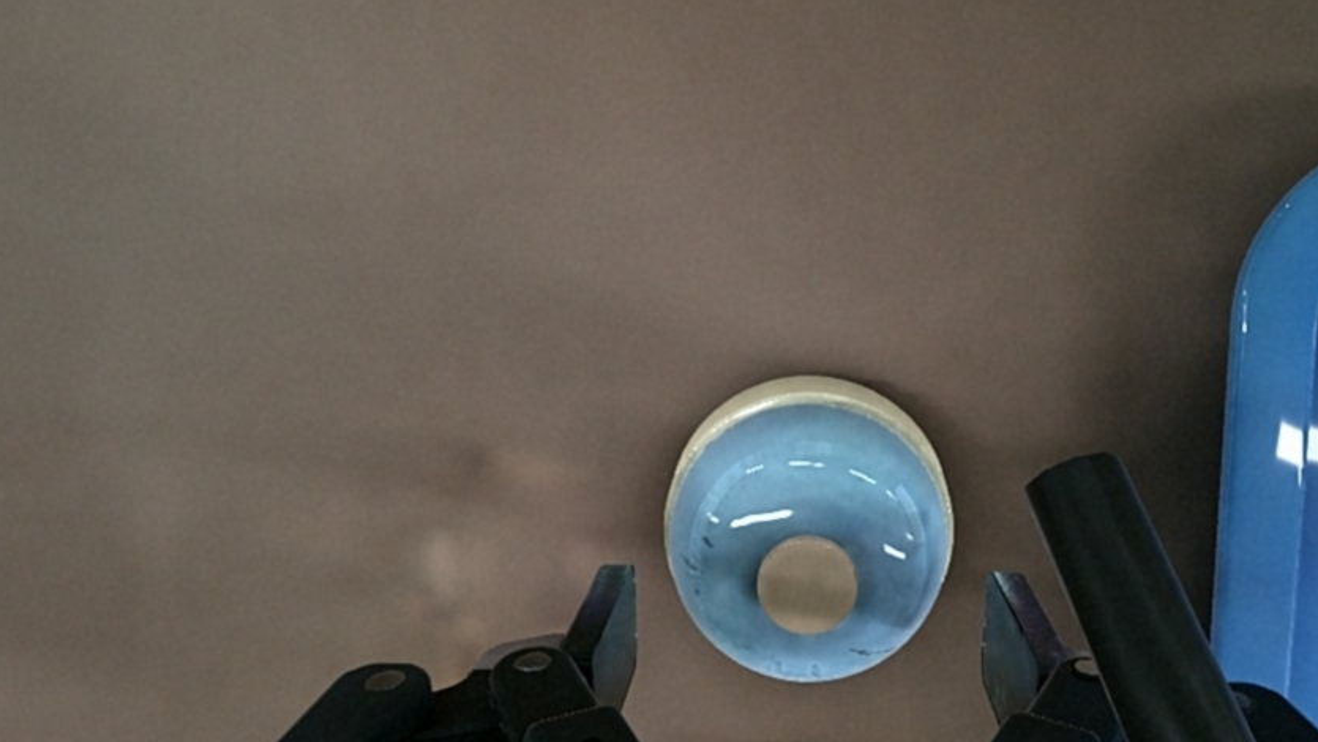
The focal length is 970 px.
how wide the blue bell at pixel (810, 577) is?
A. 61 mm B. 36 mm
A
